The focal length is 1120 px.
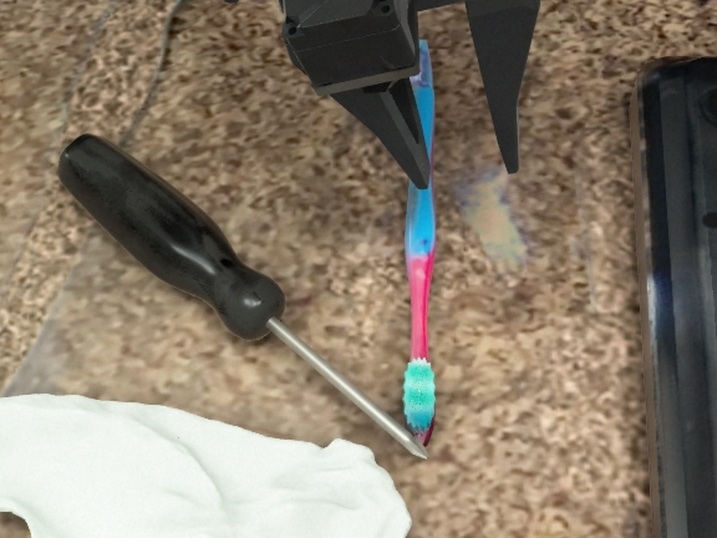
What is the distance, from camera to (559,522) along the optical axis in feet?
1.29

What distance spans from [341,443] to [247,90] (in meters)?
0.17

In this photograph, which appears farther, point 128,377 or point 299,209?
point 299,209

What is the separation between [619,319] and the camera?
16.75 inches

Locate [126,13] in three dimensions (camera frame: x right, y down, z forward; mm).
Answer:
(-105, -116, 503)

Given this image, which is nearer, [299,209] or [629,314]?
[629,314]

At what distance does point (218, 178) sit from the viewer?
462 millimetres

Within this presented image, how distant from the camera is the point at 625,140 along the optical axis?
1.506ft

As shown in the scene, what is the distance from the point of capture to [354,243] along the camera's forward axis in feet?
1.46

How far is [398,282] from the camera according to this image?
43.7cm

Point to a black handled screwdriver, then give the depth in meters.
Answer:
[130, 204], 0.425 meters

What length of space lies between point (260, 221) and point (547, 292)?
117 mm

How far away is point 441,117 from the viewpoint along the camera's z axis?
46.9 centimetres

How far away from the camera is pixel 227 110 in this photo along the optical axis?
477 millimetres

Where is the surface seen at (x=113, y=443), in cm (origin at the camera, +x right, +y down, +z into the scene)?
(-8.3, 5.9, 37.5)

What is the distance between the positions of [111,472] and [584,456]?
0.17m

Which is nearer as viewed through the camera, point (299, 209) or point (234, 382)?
point (234, 382)

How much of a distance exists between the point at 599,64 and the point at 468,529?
206 mm
